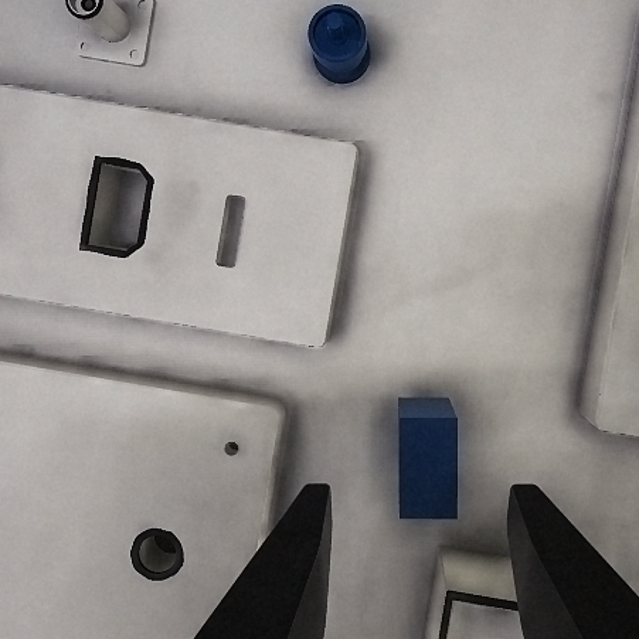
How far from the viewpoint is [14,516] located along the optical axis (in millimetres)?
156

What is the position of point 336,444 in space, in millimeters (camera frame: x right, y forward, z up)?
(5, 153, -31)

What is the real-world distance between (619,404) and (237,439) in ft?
0.294

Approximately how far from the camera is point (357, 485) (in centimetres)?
15.4

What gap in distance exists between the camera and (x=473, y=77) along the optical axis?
14.0 cm

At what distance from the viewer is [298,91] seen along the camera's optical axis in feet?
0.477

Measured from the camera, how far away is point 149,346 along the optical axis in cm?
15.7

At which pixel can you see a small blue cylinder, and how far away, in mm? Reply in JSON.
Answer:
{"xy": [340, 44], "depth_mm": 130}

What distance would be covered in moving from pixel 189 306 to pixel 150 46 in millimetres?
67

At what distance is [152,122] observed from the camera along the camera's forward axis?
0.466ft

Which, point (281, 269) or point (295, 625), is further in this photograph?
point (281, 269)

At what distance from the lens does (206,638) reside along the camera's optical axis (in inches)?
2.87

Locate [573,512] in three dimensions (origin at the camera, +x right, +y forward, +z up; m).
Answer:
(0.064, 0.148, -0.048)

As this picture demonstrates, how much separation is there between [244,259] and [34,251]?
50 millimetres

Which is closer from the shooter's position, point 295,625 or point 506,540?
point 295,625

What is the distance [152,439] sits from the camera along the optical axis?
150 mm

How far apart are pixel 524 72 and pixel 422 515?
0.107 meters
